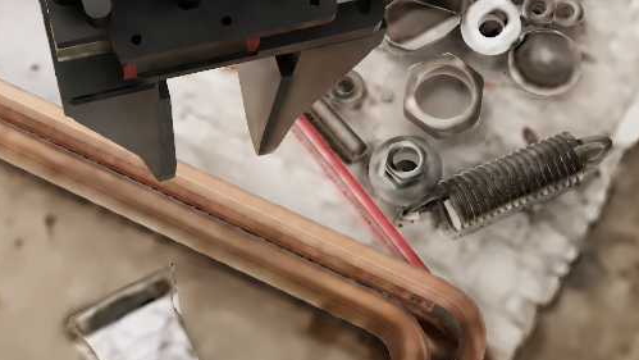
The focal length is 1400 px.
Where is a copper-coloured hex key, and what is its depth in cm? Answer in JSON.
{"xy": [261, 265], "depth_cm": 42.8}
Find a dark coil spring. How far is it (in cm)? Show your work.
Position in the image: (533, 165)
Endpoints: (498, 157), (518, 206)
Size in pixels = sqrt((518 - 498)^2 + (206 - 157)^2) = 53 px
Actual size ≈ 1.6 cm
Depth = focal length * actual size / size in pixels = 1400 * 1.6 / 53 = 42.3 cm
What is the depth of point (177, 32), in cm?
30.5
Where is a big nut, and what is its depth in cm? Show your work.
Position in the image: (475, 82)
Endpoints: (437, 139), (448, 52)
Size in pixels = sqrt((448 - 437)^2 + (139 - 52)^2) = 88 px
Actual size ≈ 2.9 cm
Depth = focal length * actual size / size in pixels = 1400 * 2.9 / 88 = 46.1 cm
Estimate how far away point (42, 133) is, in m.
0.458
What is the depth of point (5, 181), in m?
0.457
